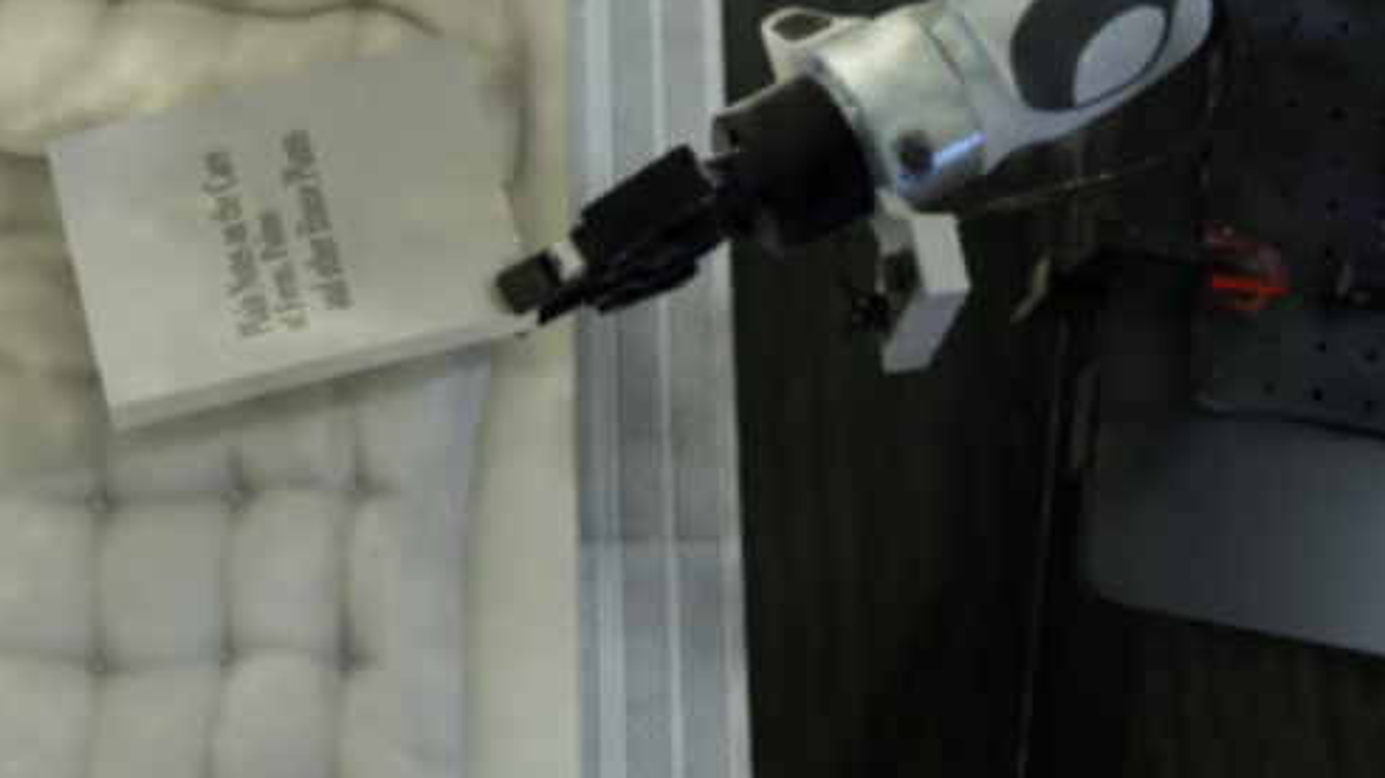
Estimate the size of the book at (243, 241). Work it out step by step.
True span ≈ 20.3 cm
Endpoints: (79, 283), (501, 177)
Apparent span = √((501 - 79)² + (283 - 177)²) = 435 px
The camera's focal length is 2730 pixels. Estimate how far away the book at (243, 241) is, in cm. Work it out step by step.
Depth = focal length · true span / apparent span = 2730 · 20.3 / 435 = 127.4 cm
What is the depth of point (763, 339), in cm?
216.5
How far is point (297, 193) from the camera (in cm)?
127.4
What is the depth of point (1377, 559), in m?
1.339
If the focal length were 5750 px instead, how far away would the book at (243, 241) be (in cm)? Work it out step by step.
Depth = focal length · true span / apparent span = 5750 · 20.3 / 435 = 268.3 cm
